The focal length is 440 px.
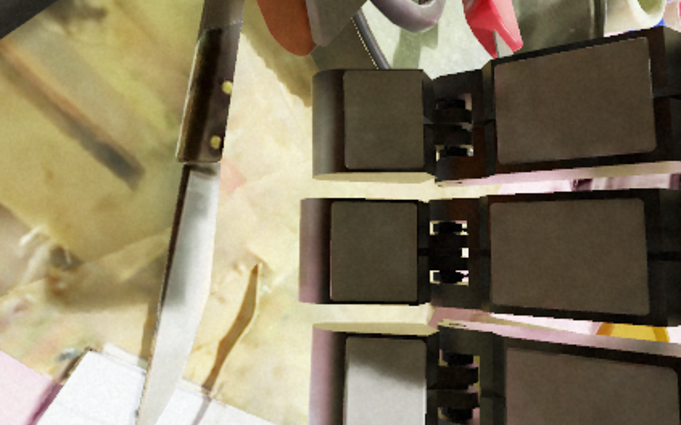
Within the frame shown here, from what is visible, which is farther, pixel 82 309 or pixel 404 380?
pixel 82 309

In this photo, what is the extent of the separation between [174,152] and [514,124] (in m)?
0.134

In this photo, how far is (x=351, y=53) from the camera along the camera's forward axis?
19.2cm

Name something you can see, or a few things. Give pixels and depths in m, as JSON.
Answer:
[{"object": "kitchen knife", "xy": [213, 47], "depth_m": 0.182}]

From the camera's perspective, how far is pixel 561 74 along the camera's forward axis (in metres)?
0.109

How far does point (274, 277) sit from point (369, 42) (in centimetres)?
11.5

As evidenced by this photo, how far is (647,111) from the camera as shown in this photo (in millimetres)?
102

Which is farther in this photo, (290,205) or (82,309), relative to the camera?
(290,205)

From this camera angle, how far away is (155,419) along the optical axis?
173 mm

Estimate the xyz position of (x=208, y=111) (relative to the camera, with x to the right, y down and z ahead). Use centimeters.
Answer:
(-5.5, -4.2, 18.0)

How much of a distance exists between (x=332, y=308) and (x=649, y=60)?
17.4 centimetres

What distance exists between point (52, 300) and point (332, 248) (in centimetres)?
11.3

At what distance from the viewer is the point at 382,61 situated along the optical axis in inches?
6.85

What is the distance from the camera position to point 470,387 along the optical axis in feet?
0.413

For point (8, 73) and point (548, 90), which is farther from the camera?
point (8, 73)

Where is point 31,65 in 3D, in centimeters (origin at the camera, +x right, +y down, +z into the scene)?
(-11.1, -5.3, 15.1)

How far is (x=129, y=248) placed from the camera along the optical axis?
17.2 centimetres

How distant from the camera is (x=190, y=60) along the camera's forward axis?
7.37 inches
